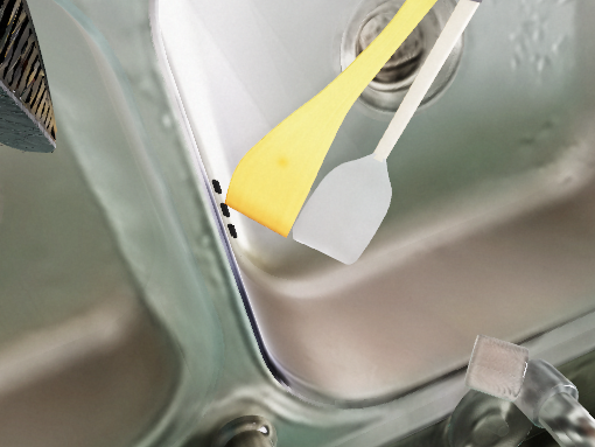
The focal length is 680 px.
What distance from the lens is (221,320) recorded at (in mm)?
409

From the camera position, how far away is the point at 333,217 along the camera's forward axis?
1.932ft

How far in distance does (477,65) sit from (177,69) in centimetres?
25.9

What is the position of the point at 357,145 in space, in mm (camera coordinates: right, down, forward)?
(51, -66, 578)

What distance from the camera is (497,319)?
1.708 feet

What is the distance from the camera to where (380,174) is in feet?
1.885

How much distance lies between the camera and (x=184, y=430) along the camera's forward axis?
43.6 cm

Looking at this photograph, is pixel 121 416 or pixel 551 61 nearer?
pixel 121 416

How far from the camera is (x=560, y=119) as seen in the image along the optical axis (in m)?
0.629

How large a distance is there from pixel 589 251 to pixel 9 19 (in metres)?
0.519

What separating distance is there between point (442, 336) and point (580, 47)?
0.289 m

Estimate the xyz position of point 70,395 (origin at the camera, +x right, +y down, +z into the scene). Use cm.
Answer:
(-16.9, 12.7, 50.4)

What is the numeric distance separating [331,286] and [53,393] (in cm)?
24.2

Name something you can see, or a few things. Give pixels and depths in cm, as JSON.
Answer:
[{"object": "grey spatula", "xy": [363, 193], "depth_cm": 58.2}, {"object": "yellow spatula", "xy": [277, 191], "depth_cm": 55.0}]

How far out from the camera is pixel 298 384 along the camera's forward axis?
1.499ft

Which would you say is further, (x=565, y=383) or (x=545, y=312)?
(x=545, y=312)

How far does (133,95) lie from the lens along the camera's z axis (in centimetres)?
34.1

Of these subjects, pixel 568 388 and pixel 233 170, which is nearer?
pixel 568 388
